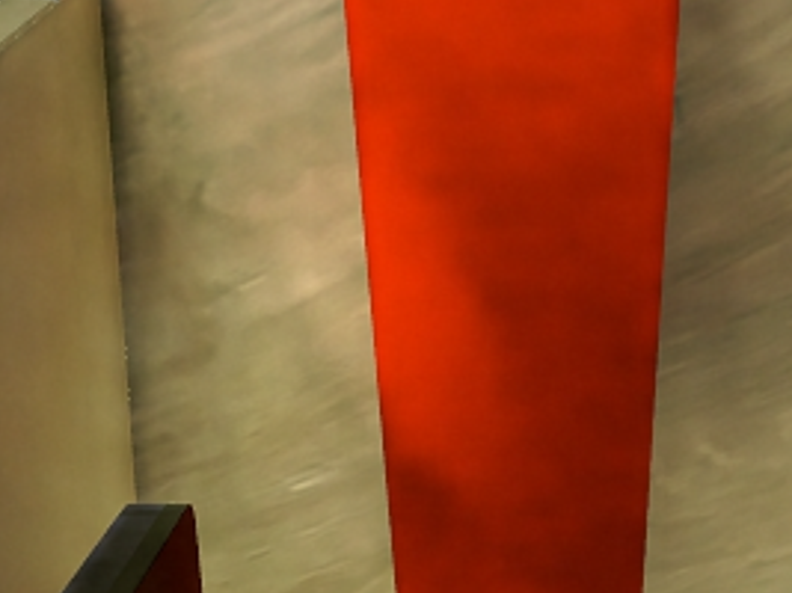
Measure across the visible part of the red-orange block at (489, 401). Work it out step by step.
Physical size ≈ 4.5 cm
Edge pixels: (379, 401), (655, 401)
Size in the image = 655 - 379 = 276 px
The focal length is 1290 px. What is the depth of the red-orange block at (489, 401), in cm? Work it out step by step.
Depth = focal length · physical size / size in the image = 1290 · 4.5 / 276 = 21.0 cm
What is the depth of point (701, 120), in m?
0.406
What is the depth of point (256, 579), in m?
0.506
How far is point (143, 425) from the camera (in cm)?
46.8
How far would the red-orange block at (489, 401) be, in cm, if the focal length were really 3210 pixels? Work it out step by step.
Depth = focal length · physical size / size in the image = 3210 · 4.5 / 276 = 52.3 cm
